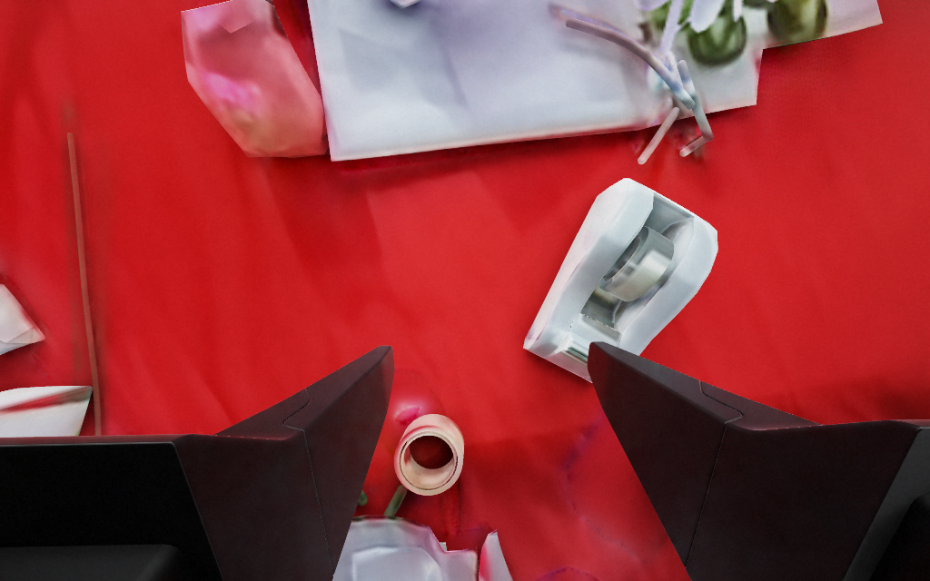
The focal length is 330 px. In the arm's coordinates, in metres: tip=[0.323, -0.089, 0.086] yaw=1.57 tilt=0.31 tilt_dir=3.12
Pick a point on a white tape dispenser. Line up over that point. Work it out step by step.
White tape dispenser: pixel (638, 283)
Spot straight below the gripper: (478, 328)
Gap right in the picture: about 0.073 m
Gap up in the picture: about 0.024 m
Picture right, in the arm's axes = (cos(yaw), sin(yaw)) = (cos(1.57), sin(1.57)) = (0.001, 1.000)
Picture up, in the arm's axes = (-sin(yaw), cos(yaw)) = (-1.000, 0.001)
Move = gap right * picture right + gap up * picture up = 0.073 * (0.001, 1.000) + 0.024 * (-1.000, 0.001) = (-0.024, 0.073) m
Target = tip + move = (0.323, -0.089) + (-0.024, 0.073) = (0.299, -0.016) m
Length of the move = sqrt((-0.024)^2 + 0.073^2) = 0.077 m
Already lined up (within 0.02 m)? 0.077 >= 0.02, so no
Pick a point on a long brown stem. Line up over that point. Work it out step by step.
Long brown stem: pixel (91, 338)
Spot straight below the gripper: (478, 328)
Gap right in the picture: about -0.217 m
Gap up in the picture: about -0.001 m
Picture right, in the arm's axes = (cos(yaw), sin(yaw)) = (cos(1.57), sin(1.57)) = (0.001, 1.000)
Picture up, in the arm's axes = (-sin(yaw), cos(yaw)) = (-1.000, 0.001)
Move = gap right * picture right + gap up * picture up = -0.217 * (0.001, 1.000) + (-0.001) * (-1.000, 0.001) = (0.001, -0.217) m
Target = tip + move = (0.323, -0.089) + (0.001, -0.217) = (0.324, -0.306) m
Length of the move = sqrt(0.001^2 + (-0.217)^2) = 0.217 m
Already lined up (within 0.02 m)? 0.217 >= 0.02, so no
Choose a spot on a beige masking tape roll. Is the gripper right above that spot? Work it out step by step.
Beige masking tape roll: pixel (404, 470)
Spot straight below the gripper: (478, 328)
Gap right in the picture: about -0.040 m
Gap up in the picture: about -0.072 m
Picture right, in the arm's axes = (cos(yaw), sin(yaw)) = (cos(1.57), sin(1.57)) = (0.001, 1.000)
Picture up, in the arm's axes = (-sin(yaw), cos(yaw)) = (-1.000, 0.001)
Move = gap right * picture right + gap up * picture up = -0.040 * (0.001, 1.000) + (-0.072) * (-1.000, 0.001) = (0.072, -0.040) m
Target = tip + move = (0.323, -0.089) + (0.072, -0.040) = (0.395, -0.129) m
Length of the move = sqrt(0.072^2 + (-0.040)^2) = 0.082 m
Lined up (within 0.02 m)? 0.082 >= 0.02, so no
